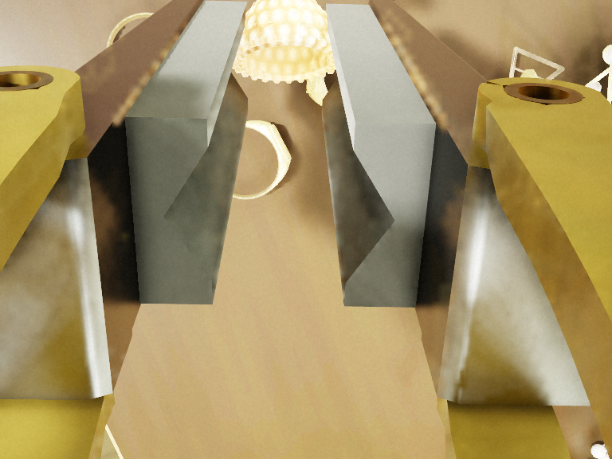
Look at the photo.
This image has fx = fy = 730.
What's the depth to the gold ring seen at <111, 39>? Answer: 17.7 centimeters
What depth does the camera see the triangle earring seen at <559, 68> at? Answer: 19.0 centimeters
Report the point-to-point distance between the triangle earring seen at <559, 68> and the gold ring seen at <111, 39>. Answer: 11.4 centimeters
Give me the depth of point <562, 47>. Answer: 19.2 centimeters
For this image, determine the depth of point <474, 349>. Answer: 6.2 centimeters
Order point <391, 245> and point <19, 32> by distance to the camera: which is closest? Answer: Point <391, 245>
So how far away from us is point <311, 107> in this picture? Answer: 18.7 centimeters
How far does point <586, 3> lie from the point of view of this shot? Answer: 19.2 centimeters
